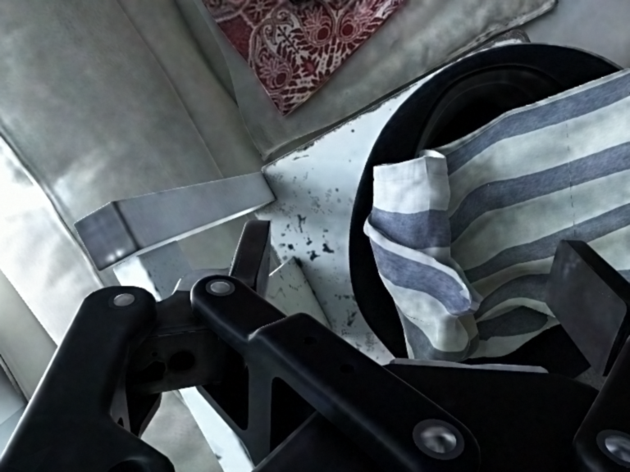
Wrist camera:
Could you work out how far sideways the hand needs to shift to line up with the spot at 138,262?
0.13 m to the left
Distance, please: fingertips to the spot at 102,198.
0.41 m
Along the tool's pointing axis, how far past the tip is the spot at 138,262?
0.10 m
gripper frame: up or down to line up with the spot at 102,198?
down
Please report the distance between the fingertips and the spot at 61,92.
0.44 m
